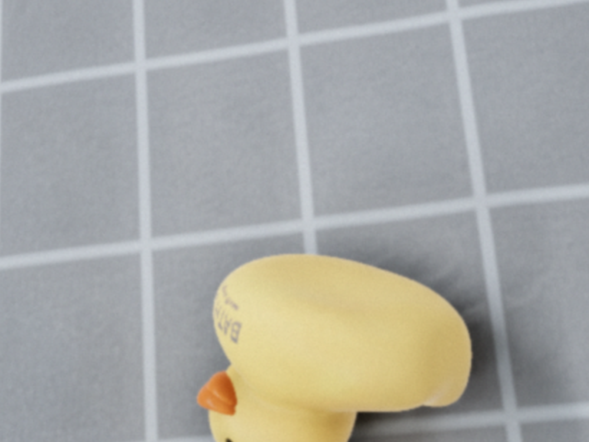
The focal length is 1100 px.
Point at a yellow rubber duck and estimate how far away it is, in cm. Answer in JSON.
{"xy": [296, 388], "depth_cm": 20.4}
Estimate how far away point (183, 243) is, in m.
0.258
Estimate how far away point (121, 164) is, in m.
0.269
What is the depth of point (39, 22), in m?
0.287
